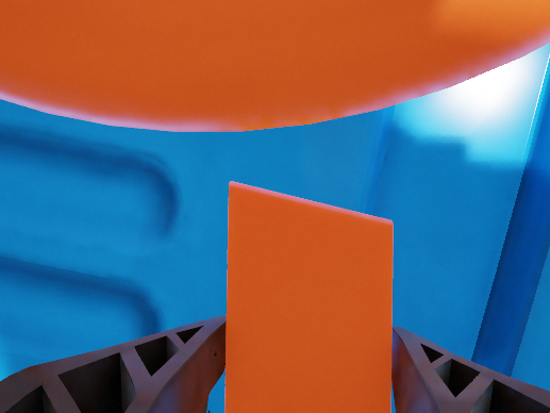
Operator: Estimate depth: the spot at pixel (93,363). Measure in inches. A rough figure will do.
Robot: 3 inches
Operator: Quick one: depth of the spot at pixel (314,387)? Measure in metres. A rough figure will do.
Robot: 0.11 metres
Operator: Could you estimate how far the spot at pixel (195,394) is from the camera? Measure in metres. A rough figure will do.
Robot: 0.09 metres
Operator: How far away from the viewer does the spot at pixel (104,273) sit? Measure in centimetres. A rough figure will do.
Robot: 17 centimetres
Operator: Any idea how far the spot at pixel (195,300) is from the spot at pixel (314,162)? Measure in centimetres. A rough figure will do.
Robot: 4 centimetres
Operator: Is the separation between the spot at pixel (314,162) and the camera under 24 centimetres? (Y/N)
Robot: Y
